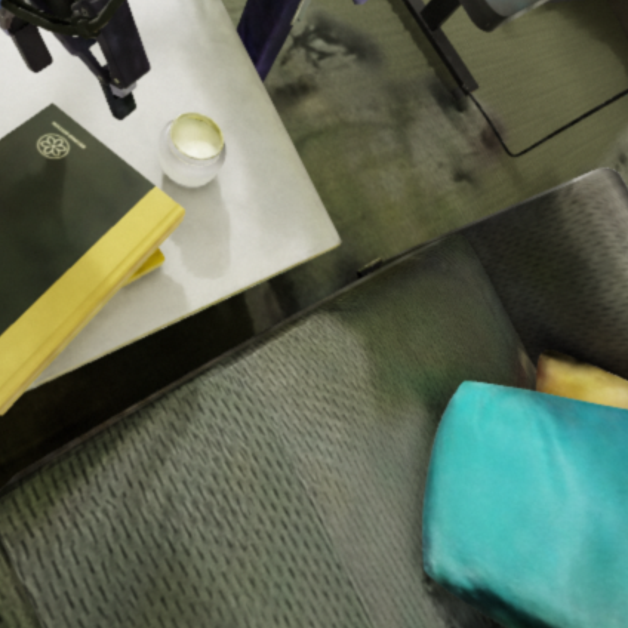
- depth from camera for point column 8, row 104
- Roughly 42.1 cm
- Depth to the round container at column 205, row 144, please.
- Roughly 45.6 cm
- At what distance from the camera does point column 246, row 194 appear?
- Roughly 53.8 cm
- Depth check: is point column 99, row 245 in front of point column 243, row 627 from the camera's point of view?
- Yes
